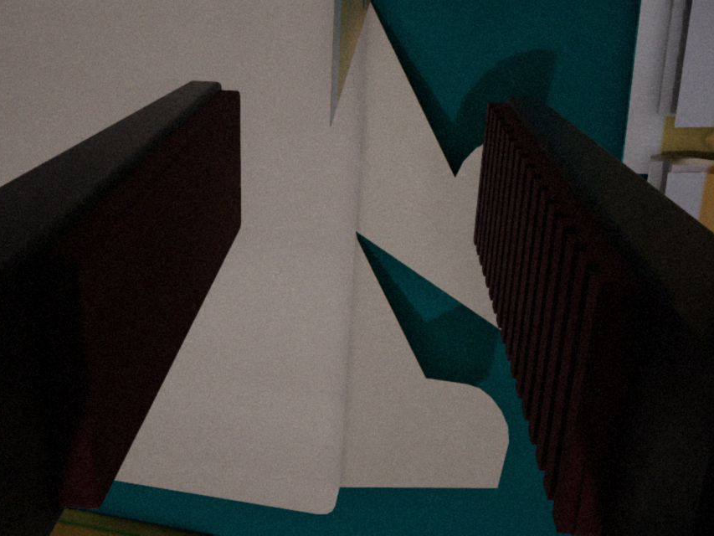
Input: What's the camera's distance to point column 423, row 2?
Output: 200mm or so.
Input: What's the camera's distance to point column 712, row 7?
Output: 179mm or so.
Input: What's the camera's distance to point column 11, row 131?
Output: 239mm or so.
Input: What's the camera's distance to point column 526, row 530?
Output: 316mm or so.
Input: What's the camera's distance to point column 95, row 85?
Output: 225mm or so.
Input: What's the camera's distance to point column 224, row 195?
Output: 113mm or so.
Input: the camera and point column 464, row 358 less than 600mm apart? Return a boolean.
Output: true
